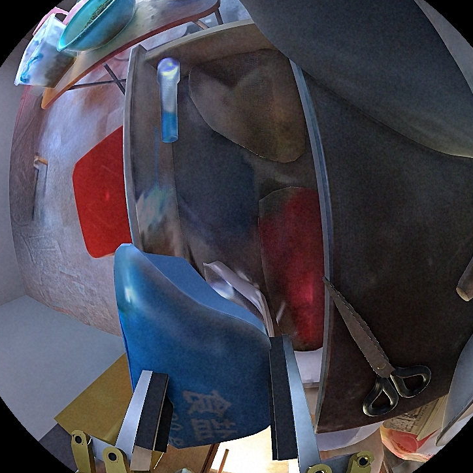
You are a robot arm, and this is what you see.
The alignment correction needed for the dark flat packet located at 242,109 in the gripper frame is 10mm to the right and 140mm up.
Measured along the approach axis, the fingertips are short of the dark flat packet located at 242,109 by 172mm.
